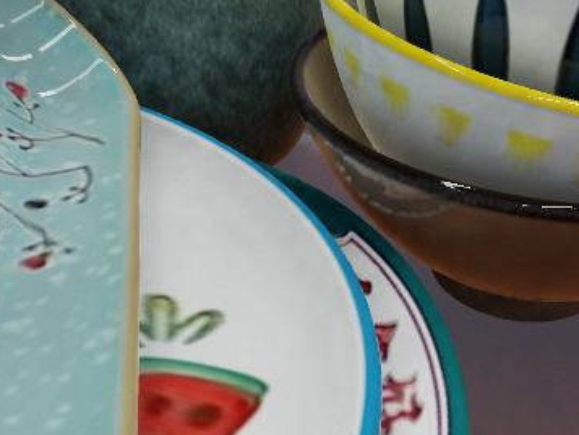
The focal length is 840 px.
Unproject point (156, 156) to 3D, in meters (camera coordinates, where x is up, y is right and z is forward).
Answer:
(0.015, -0.032, 0.206)

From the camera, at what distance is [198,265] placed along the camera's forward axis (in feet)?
0.591

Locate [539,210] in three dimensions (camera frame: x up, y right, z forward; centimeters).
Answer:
(0.1, 4.6, 15.4)

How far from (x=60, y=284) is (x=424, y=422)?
0.064m

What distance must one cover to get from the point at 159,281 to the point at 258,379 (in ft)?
0.120

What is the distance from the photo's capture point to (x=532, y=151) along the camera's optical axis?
0.158m

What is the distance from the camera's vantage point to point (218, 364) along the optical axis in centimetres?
15.4

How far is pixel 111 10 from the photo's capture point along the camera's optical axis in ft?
0.728

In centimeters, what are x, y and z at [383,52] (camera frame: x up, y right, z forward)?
(3.2, 1.9, 16.6)

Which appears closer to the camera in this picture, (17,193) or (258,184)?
(17,193)

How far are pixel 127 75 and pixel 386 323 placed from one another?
0.107m

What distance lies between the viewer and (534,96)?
0.149 meters

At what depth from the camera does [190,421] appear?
5.59 inches

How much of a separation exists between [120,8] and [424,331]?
0.393ft

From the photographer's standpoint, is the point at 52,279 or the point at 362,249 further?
the point at 362,249

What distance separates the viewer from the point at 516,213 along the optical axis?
0.156 metres

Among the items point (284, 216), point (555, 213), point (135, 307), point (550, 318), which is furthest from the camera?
point (550, 318)

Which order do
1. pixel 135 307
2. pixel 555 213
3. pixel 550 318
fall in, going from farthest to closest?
pixel 550 318 → pixel 555 213 → pixel 135 307

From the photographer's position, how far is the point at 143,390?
14.8 centimetres

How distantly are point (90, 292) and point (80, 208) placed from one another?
27 millimetres

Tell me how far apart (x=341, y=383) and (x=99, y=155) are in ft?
0.235

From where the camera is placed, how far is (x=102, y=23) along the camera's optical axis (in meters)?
0.224
